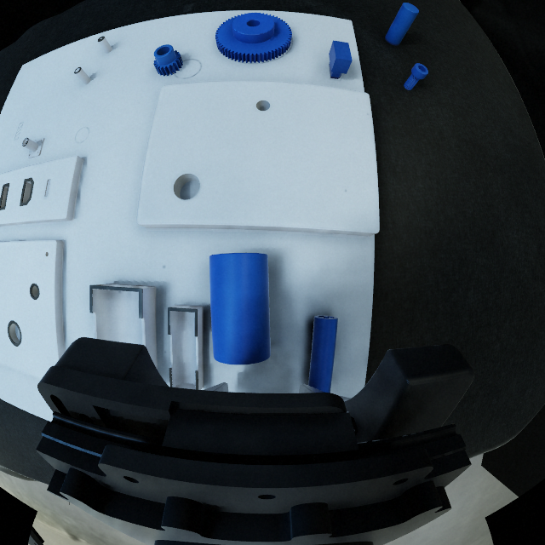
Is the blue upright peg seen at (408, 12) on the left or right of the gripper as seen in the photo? right
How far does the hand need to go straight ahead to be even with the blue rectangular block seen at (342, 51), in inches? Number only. 3.5
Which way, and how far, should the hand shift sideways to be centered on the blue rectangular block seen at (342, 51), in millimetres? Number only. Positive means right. 57
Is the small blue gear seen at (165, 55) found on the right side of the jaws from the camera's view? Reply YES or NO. NO
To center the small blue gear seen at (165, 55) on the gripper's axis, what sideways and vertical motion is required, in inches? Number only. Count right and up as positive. (-2.9, 8.3)
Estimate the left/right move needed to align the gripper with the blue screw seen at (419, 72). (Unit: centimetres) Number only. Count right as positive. 12.4
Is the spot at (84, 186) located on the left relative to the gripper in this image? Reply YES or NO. YES
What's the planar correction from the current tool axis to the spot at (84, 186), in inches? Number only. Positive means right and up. (-5.3, 4.6)
